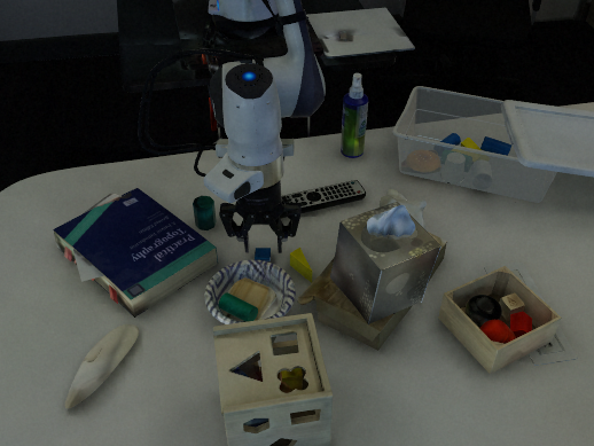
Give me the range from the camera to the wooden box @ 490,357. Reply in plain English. I'd estimate 1009 millimeters.
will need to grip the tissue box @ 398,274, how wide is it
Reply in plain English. Probably around 167 millimeters.
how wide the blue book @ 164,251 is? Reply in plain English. The blue book @ 164,251: about 211 millimeters.
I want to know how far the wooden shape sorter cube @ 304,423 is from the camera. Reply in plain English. It's 863 millimeters away.
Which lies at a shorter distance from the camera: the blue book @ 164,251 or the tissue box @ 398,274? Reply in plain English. The tissue box is closer to the camera.
